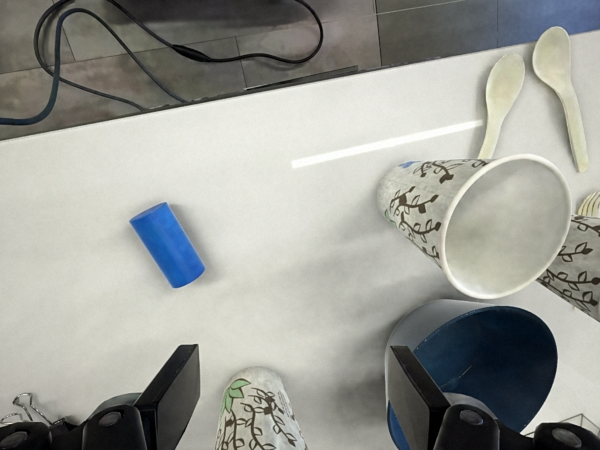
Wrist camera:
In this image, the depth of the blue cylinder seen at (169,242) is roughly 24 centimetres.
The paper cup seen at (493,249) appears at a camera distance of 24 centimetres.
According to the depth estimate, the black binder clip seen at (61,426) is 28 centimetres from the camera.
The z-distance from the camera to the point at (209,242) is 27 centimetres.
